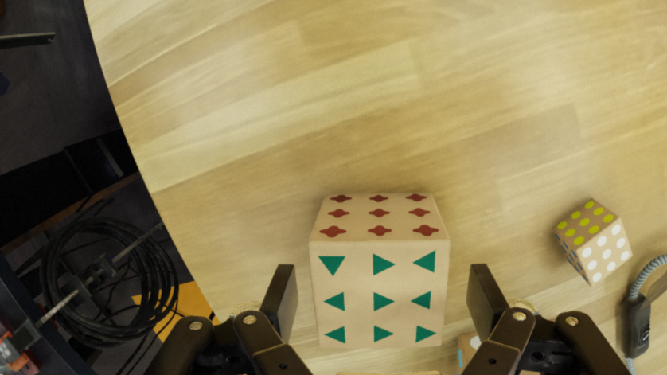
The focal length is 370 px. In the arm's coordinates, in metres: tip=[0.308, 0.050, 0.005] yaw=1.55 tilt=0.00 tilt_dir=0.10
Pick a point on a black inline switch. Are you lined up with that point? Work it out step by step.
Black inline switch: at (639, 310)
Where the gripper would land: (381, 246)
Gap right in the picture ≈ 0.176 m
Gap up in the picture ≈ -0.052 m
Picture right, in the arm's axes = (cos(yaw), sin(yaw)) = (cos(1.55), sin(1.55)) = (0.021, 1.000)
Picture up, in the arm's axes = (-sin(yaw), cos(yaw)) = (-1.000, 0.021)
Move = gap right * picture right + gap up * picture up = 0.176 * (0.021, 1.000) + (-0.052) * (-1.000, 0.021) = (0.056, 0.175) m
Target = tip + move = (0.308, 0.050) + (0.056, 0.175) = (0.364, 0.225) m
Distance to move = sqrt(0.056^2 + 0.175^2) = 0.184 m
Lined up (within 0.02 m)? 0.184 >= 0.02, so no
